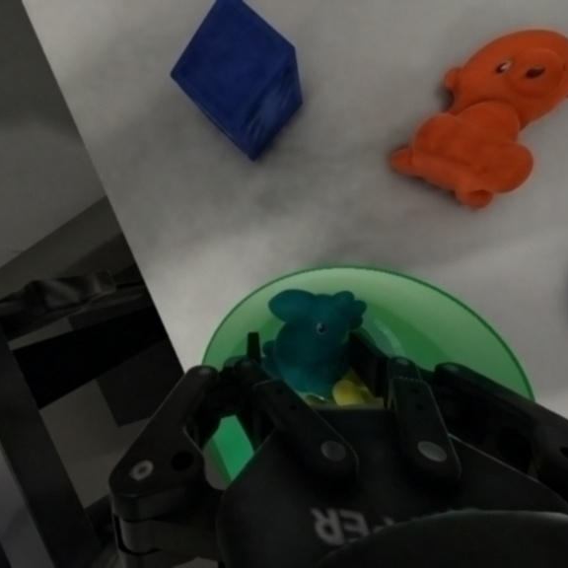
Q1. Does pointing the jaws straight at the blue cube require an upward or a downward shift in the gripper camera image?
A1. up

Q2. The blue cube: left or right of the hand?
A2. left

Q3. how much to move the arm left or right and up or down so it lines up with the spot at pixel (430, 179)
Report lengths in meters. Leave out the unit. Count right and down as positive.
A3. (0.078, -0.103)

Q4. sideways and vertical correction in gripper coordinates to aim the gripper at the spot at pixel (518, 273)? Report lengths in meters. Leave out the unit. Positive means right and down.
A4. (0.137, -0.045)

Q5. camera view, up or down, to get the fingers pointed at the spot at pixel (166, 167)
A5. up

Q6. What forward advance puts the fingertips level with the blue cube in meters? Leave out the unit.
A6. 0.009

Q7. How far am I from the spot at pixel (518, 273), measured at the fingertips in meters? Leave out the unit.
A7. 0.144

